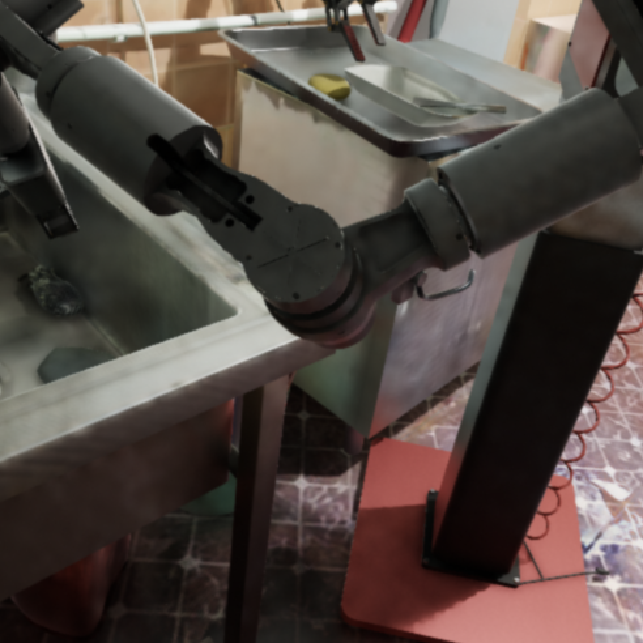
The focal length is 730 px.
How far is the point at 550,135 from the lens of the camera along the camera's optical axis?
1.557ft

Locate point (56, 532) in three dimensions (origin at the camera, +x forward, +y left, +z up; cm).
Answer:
(74.5, 26.2, -21.0)

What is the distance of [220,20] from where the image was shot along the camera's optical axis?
1.510 m

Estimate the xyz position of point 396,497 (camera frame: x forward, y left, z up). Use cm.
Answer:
(154.6, -16.3, -37.2)

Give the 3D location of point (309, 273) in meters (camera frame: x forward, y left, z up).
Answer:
(0.446, 0.007, 0.029)

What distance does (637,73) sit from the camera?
20.05 inches

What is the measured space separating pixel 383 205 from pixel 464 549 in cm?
66.7

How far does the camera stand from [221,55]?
5.267ft

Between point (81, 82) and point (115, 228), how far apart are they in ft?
1.491

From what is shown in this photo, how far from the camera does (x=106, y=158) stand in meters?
0.485

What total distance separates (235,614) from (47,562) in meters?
0.319

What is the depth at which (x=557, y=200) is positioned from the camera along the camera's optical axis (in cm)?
48.0

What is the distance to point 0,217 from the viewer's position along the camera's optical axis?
1239mm

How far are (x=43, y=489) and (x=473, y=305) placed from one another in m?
1.118

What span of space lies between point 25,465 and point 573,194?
1.479 ft

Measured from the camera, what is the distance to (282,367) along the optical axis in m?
0.726

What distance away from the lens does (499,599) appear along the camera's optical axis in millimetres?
1373
